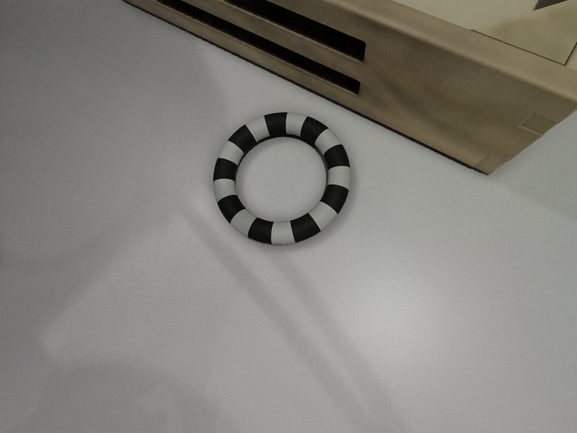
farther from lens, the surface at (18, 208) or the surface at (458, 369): the surface at (18, 208)
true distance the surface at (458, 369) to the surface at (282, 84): 14 cm
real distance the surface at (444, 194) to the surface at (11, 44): 25 cm
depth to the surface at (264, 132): 15 cm
